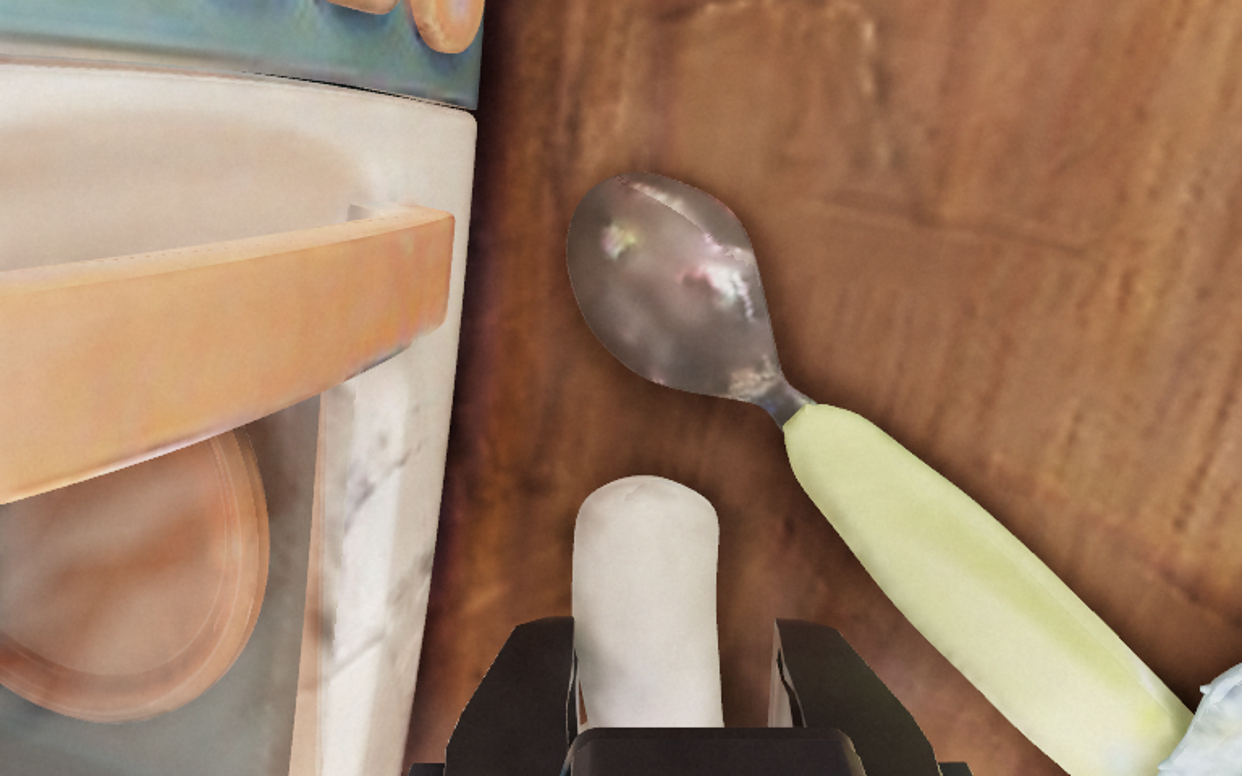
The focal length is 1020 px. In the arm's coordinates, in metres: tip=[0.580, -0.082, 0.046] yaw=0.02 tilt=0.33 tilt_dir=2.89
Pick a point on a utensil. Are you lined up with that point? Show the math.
Utensil: pixel (629, 264)
Spot straight below the gripper: (694, 629)
Gap right in the picture ≈ -0.010 m
Gap up in the picture ≈ 0.067 m
Picture right, in the arm's axes = (cos(yaw), sin(yaw)) = (cos(0.02), sin(0.02)) = (1.000, 0.020)
Picture up, in the arm's axes = (-sin(yaw), cos(yaw)) = (-0.020, 1.000)
Move = gap right * picture right + gap up * picture up = -0.010 * (1.000, 0.020) + 0.067 * (-0.020, 1.000) = (-0.011, 0.067) m
New position = tip + move = (0.580, -0.082) + (-0.011, 0.067) = (0.569, -0.015) m
Distance to move = sqrt((-0.011)^2 + 0.067^2) = 0.068 m
Lined up (within 0.02 m)? 0.068 >= 0.02, so no
